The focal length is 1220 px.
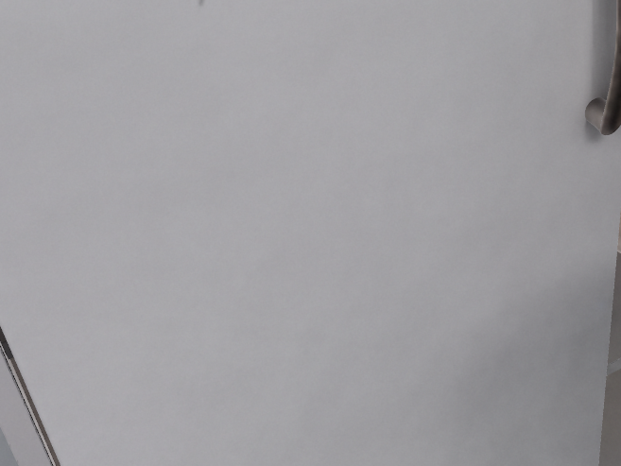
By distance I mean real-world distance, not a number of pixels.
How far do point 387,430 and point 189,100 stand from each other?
0.242 meters

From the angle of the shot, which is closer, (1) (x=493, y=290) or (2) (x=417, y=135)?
(2) (x=417, y=135)

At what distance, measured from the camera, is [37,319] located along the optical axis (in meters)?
0.456

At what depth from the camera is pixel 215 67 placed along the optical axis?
1.390 feet

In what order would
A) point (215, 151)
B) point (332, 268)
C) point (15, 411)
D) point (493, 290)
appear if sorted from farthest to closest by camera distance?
point (493, 290) → point (332, 268) → point (15, 411) → point (215, 151)

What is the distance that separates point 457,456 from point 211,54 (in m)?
0.312

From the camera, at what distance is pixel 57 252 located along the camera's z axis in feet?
1.448

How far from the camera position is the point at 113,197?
1.436 feet

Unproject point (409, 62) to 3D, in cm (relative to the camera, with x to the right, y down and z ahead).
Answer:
(3.8, -6.5, 46.3)

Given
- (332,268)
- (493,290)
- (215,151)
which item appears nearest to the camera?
(215,151)

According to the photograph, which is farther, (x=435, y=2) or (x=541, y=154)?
(x=541, y=154)

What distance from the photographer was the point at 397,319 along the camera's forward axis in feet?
1.818

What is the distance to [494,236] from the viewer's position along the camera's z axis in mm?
551

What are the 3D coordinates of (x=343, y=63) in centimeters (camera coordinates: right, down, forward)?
(1.2, -6.2, 44.9)

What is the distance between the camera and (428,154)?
0.499 meters

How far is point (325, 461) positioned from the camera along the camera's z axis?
0.595 meters

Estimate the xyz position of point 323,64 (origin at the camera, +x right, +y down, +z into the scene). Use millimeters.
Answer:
(5, -61, 445)

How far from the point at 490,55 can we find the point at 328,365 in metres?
0.161

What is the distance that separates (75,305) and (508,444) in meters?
0.297

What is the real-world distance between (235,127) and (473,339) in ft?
0.666

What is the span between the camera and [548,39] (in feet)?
1.608

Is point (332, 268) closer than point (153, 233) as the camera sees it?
No

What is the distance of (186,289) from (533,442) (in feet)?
0.910
